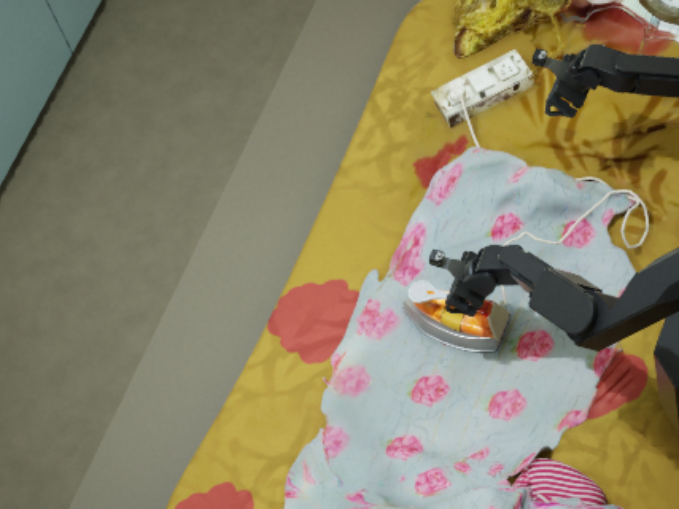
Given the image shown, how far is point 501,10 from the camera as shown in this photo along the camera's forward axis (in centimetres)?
466.8

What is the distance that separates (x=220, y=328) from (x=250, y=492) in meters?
0.409

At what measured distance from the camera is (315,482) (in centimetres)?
415.8

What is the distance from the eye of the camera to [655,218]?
434.1cm

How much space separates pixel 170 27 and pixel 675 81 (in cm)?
139.5

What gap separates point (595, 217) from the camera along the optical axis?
4352 millimetres

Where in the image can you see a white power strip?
[496, 75]

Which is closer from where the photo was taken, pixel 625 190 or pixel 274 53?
pixel 625 190

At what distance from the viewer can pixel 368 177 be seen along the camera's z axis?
4.543m

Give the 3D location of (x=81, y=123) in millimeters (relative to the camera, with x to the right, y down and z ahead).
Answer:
(-607, -309, 4793)

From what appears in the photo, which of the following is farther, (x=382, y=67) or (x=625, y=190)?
(x=382, y=67)

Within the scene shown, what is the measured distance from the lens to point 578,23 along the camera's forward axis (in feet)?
15.260

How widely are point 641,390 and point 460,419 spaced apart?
0.372m

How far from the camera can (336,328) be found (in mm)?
4351

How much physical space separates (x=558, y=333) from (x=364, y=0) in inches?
40.96

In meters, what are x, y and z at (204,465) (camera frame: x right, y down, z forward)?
(-0.281, 0.438, 4.237)

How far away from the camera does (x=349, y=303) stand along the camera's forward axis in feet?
14.365

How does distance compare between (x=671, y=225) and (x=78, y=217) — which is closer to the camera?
(x=671, y=225)
